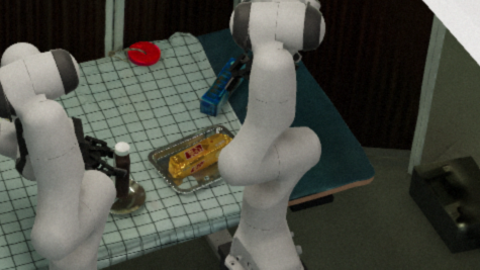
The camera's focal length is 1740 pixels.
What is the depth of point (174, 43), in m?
4.971
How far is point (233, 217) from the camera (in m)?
4.454
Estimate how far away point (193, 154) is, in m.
4.560
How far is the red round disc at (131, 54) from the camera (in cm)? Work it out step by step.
Physical size ≈ 14.8 cm
Opposite edges: (108, 54), (160, 54)
Apparent size = 160 - 108 = 52 px
Depth = focal length * physical size / apparent size = 1740 * 14.8 / 52 = 495.2 cm
